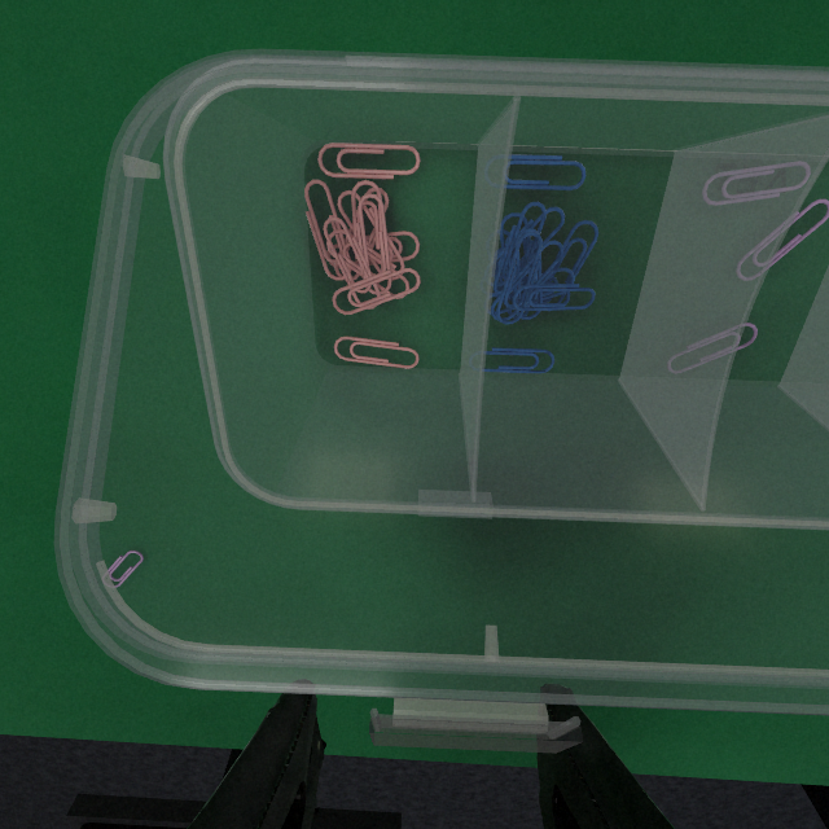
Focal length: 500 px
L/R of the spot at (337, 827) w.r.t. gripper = left
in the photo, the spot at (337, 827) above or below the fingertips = below
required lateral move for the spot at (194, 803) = left
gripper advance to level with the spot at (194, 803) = 0.130 m
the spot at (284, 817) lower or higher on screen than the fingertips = lower
